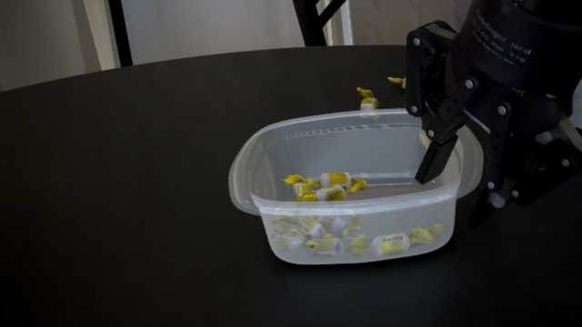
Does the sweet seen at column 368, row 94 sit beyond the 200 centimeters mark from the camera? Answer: Nope.
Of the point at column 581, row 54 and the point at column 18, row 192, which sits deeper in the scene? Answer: Farther: the point at column 18, row 192
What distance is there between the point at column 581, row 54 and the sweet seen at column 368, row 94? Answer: I'd say 41.4 centimeters.
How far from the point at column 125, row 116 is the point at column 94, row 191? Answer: Roughly 17.4 centimeters.
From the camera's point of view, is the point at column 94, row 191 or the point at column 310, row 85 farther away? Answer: Farther: the point at column 310, row 85
